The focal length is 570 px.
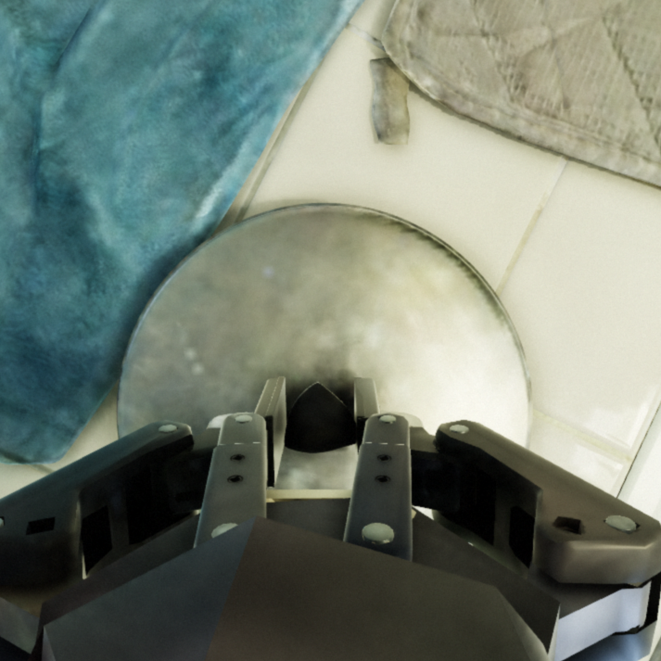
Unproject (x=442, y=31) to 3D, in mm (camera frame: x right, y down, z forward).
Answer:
(46, -123, 230)

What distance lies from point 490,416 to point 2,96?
224 millimetres

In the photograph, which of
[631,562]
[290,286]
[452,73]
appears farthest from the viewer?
[452,73]

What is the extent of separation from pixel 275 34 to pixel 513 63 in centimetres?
9.8

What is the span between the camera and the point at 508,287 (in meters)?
0.236

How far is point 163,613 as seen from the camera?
0.190 feet

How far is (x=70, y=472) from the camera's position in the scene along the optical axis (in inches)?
4.97

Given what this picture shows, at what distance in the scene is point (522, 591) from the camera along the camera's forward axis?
9.6cm

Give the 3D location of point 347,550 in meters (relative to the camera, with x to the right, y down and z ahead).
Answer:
(0.002, 0.025, 0.066)

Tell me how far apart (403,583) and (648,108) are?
0.234 metres

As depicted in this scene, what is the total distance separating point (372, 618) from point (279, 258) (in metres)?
0.164

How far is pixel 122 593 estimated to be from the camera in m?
0.066

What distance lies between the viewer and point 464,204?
236 millimetres

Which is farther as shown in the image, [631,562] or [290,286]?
[290,286]

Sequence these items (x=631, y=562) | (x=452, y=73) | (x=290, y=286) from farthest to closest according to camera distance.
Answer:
1. (x=452, y=73)
2. (x=290, y=286)
3. (x=631, y=562)

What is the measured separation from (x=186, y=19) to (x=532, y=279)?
17.5cm

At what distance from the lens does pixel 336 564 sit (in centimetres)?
6.3

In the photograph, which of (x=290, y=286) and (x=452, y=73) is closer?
(x=290, y=286)

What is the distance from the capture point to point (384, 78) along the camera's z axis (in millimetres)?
235

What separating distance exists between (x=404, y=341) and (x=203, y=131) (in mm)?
117

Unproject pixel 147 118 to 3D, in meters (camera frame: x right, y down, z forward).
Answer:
(-0.071, -0.083, 0.222)

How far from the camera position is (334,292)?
206 millimetres
